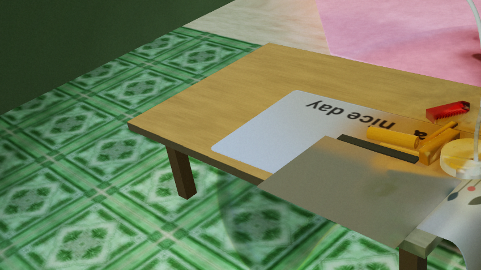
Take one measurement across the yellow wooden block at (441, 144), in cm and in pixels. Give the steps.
True size ≈ 9.9 cm
Opposite edges: (419, 161), (459, 131)
Size in pixels = √((459 − 419)² + (161 − 131)²) = 50 px
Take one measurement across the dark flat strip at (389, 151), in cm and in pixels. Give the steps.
True size ≈ 17.4 cm
Opposite edges: (338, 136), (418, 160)
Size in pixels = √((418 − 338)² + (160 − 136)²) = 84 px
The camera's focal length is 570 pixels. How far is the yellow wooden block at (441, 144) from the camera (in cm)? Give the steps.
Depth = focal length × true size / size in pixels = 570 × 9.9 / 50 = 112.9 cm
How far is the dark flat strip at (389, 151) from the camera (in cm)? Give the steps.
Depth = focal length × true size / size in pixels = 570 × 17.4 / 84 = 118.1 cm
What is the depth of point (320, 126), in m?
1.24
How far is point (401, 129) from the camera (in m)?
1.18
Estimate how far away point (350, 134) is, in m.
1.19
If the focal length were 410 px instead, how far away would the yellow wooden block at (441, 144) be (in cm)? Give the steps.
Depth = focal length × true size / size in pixels = 410 × 9.9 / 50 = 81.2 cm
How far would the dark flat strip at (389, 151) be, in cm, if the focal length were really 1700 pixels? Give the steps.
Depth = focal length × true size / size in pixels = 1700 × 17.4 / 84 = 352.1 cm
